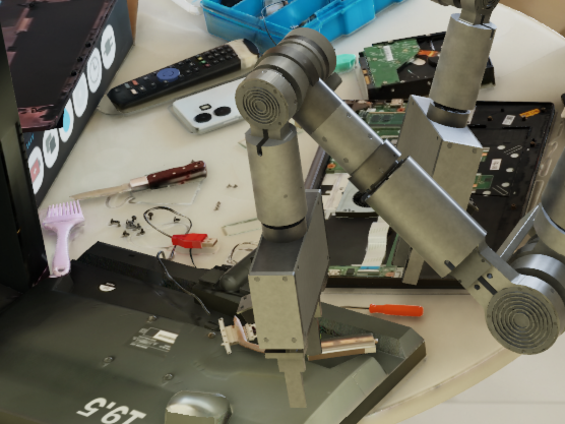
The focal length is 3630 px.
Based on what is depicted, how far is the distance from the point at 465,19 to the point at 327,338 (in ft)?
1.16

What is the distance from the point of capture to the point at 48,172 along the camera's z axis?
405.9cm

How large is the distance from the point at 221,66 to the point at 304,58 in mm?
858

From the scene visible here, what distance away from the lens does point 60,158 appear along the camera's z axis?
4095mm

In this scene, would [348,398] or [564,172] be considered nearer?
[564,172]

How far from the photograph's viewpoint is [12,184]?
378.4 cm

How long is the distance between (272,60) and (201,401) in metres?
0.40

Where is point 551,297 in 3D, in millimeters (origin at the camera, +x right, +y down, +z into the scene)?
(249, 79, 3361)

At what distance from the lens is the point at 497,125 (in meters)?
4.04

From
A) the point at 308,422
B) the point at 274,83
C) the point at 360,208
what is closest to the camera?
the point at 274,83

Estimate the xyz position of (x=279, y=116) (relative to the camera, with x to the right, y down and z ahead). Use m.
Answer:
(-0.002, -0.088, 3.331)

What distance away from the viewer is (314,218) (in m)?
3.44

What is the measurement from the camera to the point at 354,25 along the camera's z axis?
427.9 cm

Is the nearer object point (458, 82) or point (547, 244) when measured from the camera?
point (547, 244)

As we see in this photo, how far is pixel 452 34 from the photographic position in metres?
3.65

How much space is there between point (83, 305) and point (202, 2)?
65.5cm

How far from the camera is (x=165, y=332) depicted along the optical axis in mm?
3695
